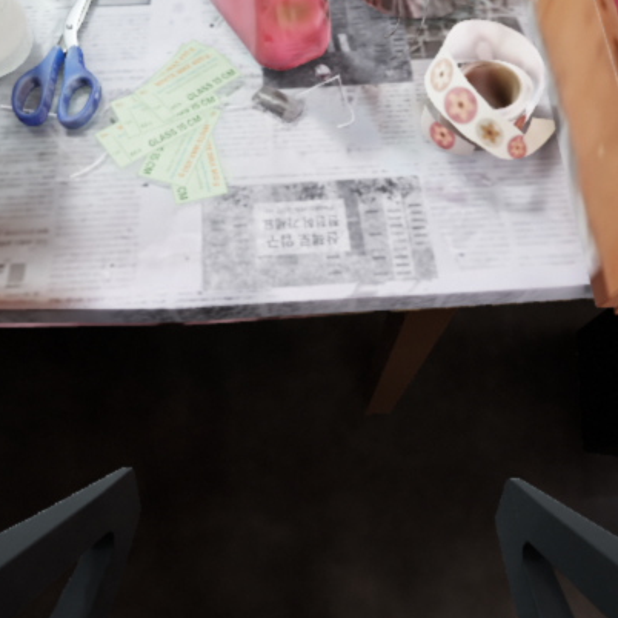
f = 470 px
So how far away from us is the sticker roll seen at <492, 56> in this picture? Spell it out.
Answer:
Fifteen inches.
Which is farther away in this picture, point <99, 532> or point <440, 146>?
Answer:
Point <440, 146>.
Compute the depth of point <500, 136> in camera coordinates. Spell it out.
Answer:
Twelve inches.
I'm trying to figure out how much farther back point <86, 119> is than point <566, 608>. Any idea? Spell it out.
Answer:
Eleven inches.
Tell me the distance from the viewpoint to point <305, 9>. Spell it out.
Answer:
Fourteen inches.
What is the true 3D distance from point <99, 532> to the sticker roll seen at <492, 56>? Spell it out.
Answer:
Sixteen inches.
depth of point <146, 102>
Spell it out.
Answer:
Fourteen inches.
